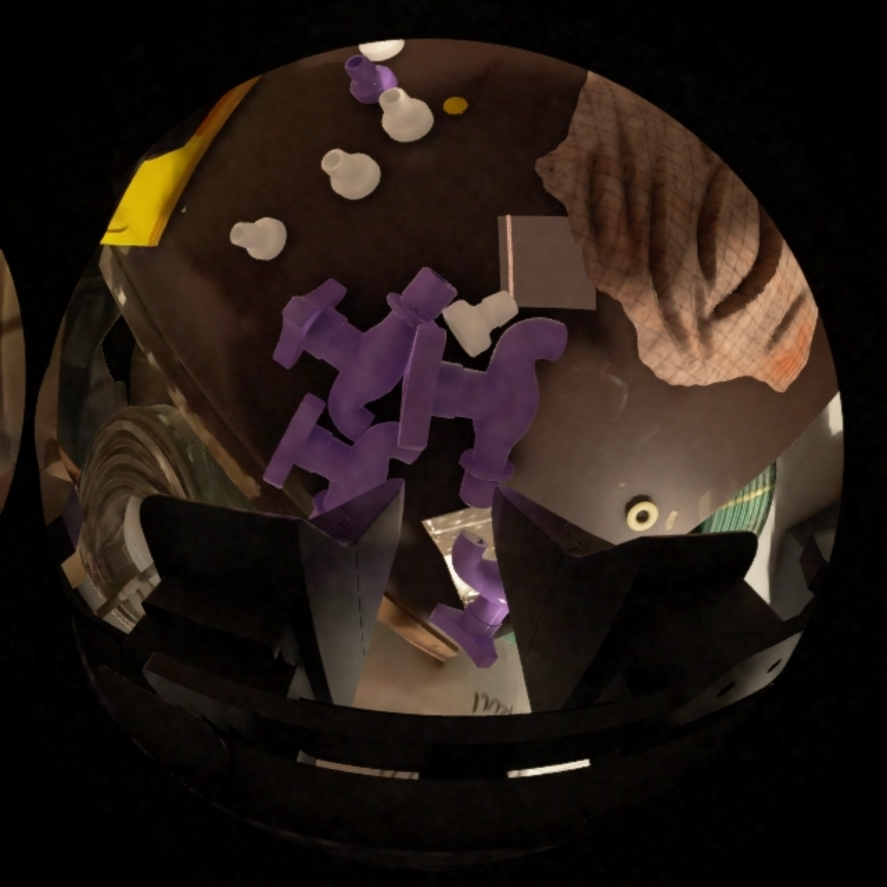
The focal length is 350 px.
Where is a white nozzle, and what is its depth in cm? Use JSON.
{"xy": [356, 178], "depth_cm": 12.8}
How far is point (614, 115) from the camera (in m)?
0.10
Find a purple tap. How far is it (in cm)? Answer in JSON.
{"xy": [506, 376], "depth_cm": 13.6}
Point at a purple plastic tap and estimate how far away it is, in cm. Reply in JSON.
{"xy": [473, 571], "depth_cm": 17.7}
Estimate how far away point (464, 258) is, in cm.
14.5
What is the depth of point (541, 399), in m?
0.16
